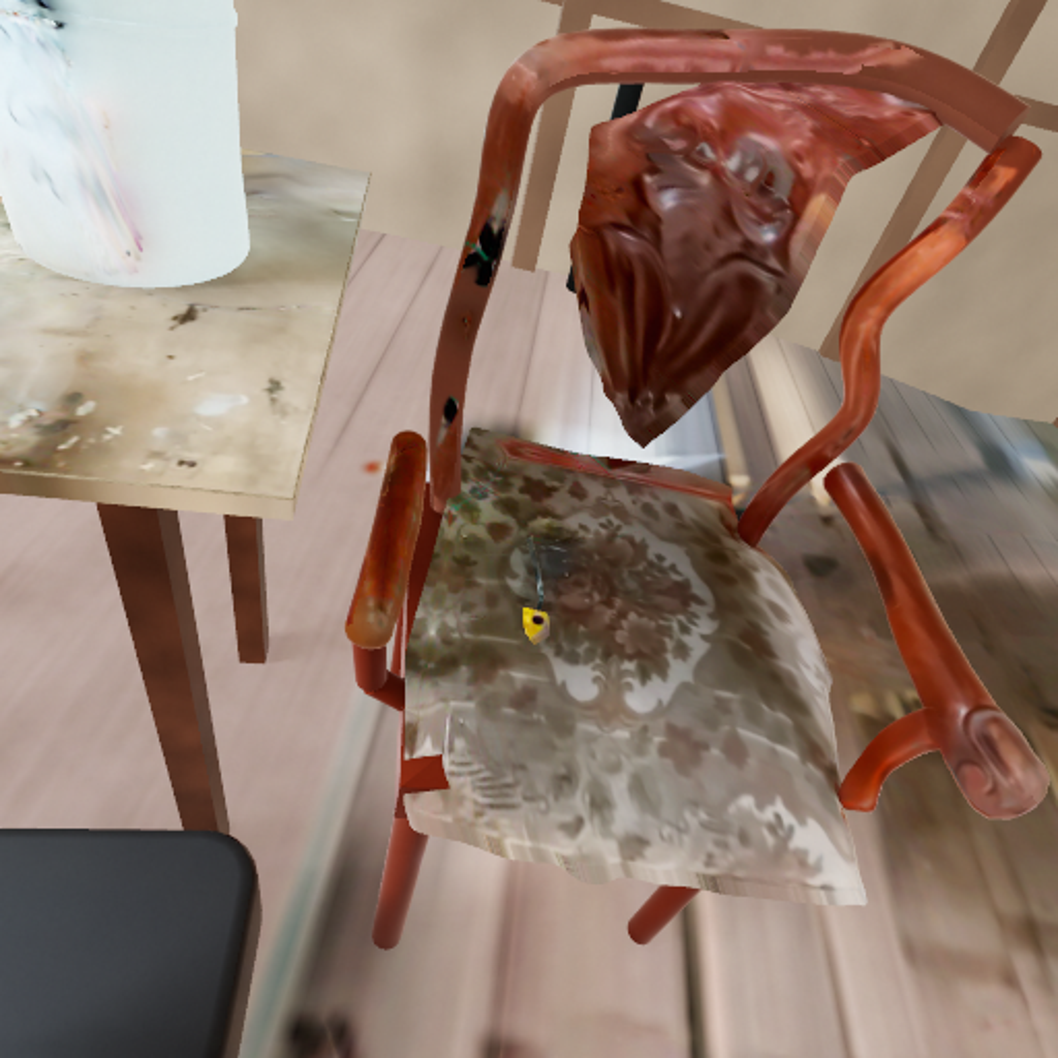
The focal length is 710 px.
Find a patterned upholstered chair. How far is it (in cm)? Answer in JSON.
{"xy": [689, 234], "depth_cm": 81.9}
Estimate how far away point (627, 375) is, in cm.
95.9
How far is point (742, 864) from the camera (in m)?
0.708
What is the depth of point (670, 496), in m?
1.017
